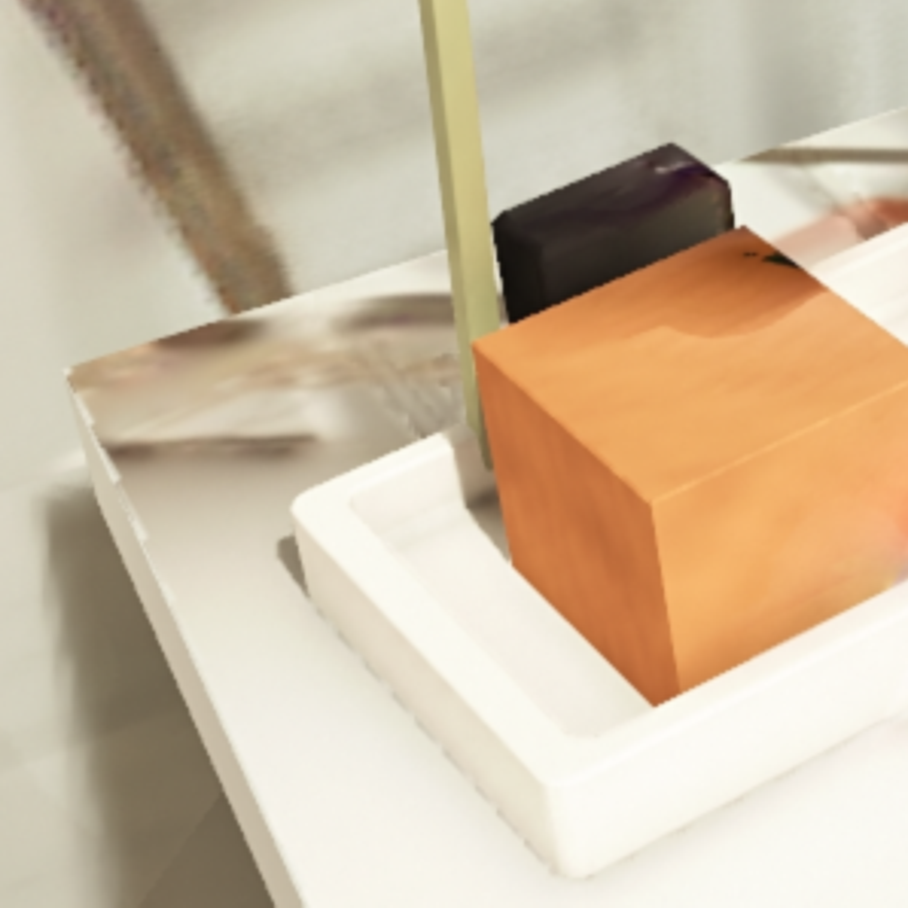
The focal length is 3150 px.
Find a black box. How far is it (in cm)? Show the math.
Pixel: (562, 254)
Edge pixels: (499, 271), (721, 175)
Apparent span = sqrt((721 - 499)^2 + (271 - 175)^2) = 242 px
Real span ≈ 3.7 cm
Distance = focal length * real span / apparent span = 3150 * 3.7 / 242 = 48.2 cm
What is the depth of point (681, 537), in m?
0.440
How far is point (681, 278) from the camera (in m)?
0.482
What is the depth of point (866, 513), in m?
0.460
